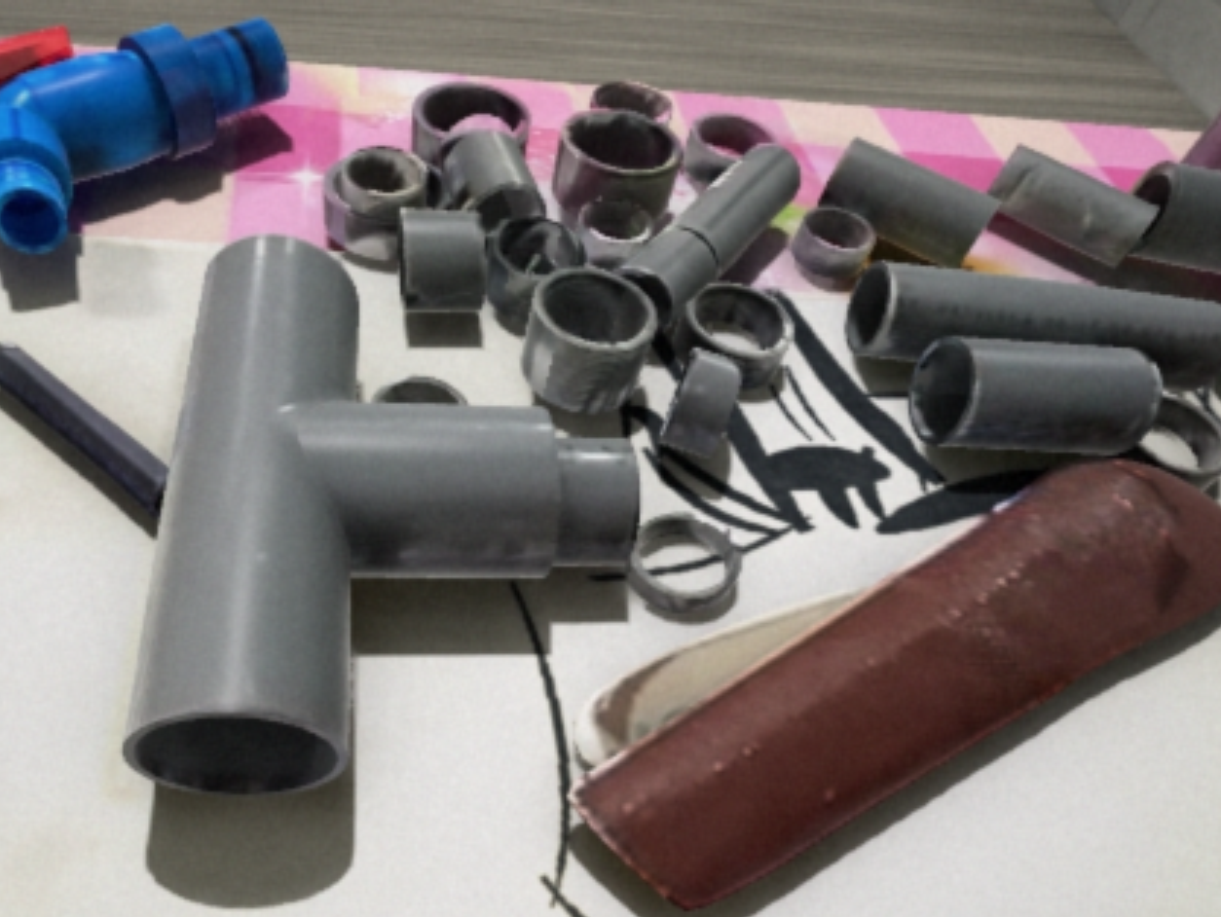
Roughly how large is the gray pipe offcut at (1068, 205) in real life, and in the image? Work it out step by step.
True span ≈ 4.4 cm
Edge pixels: (999, 174), (1139, 238)
Apparent span = sqrt((1139 - 999)^2 + (238 - 174)^2) = 154 px
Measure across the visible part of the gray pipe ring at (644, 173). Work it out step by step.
True span ≈ 3.5 cm
Edge pixels: (555, 161), (680, 166)
Apparent span = sqrt((680 - 555)^2 + (166 - 161)^2) = 125 px
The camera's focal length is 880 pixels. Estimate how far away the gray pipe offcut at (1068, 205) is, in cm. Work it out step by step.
Distance = focal length * true span / apparent span = 880 * 4.4 / 154 = 25.1 cm
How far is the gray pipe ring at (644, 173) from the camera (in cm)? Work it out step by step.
Distance = focal length * true span / apparent span = 880 * 3.5 / 125 = 24.6 cm
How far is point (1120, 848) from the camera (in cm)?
16.4
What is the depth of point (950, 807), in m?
0.17
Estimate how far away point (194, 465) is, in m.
0.15
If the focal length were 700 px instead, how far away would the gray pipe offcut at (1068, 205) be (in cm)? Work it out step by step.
Distance = focal length * true span / apparent span = 700 * 4.4 / 154 = 20.0 cm
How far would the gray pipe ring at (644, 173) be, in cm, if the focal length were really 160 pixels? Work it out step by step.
Distance = focal length * true span / apparent span = 160 * 3.5 / 125 = 4.5 cm
